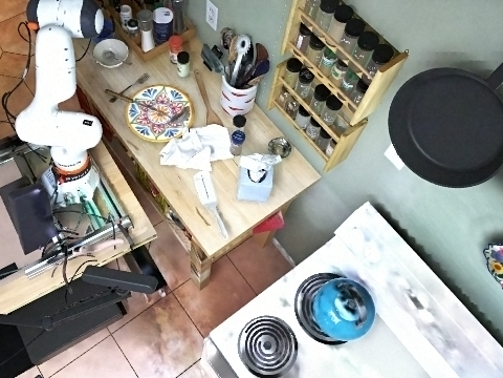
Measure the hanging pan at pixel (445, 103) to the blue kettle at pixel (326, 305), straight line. 0.74 m
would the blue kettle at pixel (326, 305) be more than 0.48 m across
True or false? false
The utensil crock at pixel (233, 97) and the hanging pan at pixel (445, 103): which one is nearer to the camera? the hanging pan
